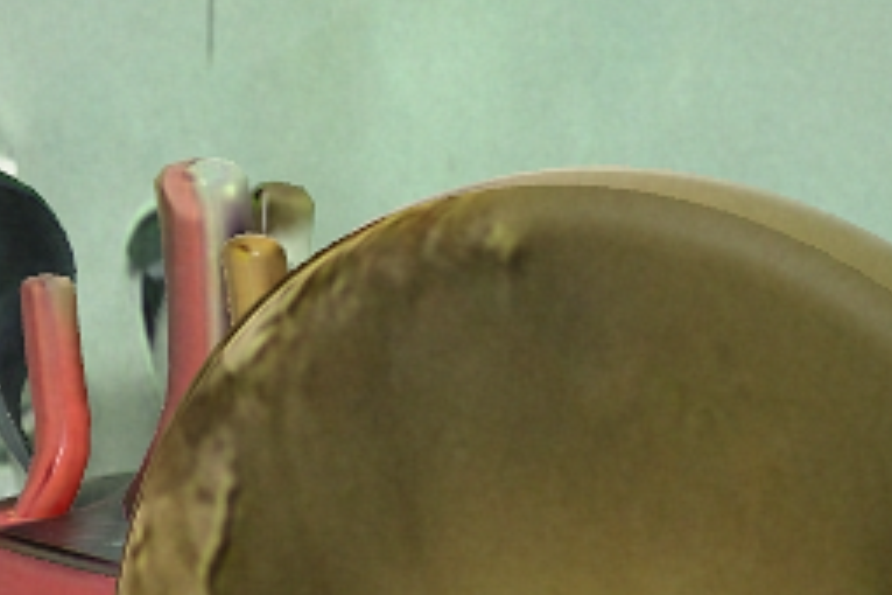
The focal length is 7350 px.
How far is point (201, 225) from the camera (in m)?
2.259
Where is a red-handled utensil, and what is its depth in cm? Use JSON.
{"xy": [50, 386], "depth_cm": 231.5}
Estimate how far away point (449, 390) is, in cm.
206.8
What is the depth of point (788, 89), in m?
2.175
